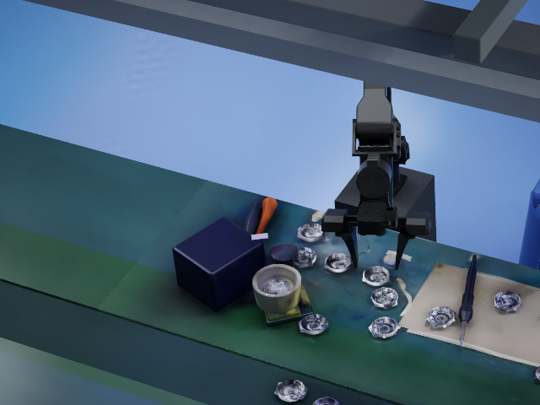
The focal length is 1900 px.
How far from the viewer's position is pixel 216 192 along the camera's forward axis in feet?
11.731

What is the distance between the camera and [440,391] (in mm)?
3117

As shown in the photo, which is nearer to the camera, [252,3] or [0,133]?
[252,3]

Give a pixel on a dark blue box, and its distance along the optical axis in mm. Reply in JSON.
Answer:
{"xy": [201, 270], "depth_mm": 3270}

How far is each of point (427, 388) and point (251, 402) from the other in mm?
291

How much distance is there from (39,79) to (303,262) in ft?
5.941

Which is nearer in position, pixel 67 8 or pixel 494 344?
pixel 67 8

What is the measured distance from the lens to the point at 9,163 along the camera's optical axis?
370.1cm

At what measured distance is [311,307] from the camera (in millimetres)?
3286

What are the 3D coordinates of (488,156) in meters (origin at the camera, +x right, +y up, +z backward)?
(0.529, 0.111, -4.606)

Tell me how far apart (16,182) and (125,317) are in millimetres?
469

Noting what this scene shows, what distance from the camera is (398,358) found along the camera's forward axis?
3.186 m

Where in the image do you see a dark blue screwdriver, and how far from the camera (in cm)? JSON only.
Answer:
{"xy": [251, 223], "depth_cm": 346.6}

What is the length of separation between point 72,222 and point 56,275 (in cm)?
15.1

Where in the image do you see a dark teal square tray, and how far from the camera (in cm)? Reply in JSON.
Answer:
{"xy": [306, 310], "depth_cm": 327.9}

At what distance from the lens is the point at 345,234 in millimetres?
3287

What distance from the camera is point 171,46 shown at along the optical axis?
16.701 ft

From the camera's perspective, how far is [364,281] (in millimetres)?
3338

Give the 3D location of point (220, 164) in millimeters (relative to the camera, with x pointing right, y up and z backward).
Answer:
(-121, 92, -4666)

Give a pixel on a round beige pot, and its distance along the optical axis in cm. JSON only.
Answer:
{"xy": [276, 287], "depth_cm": 327.7}

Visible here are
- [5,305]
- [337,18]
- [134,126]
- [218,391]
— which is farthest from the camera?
[134,126]
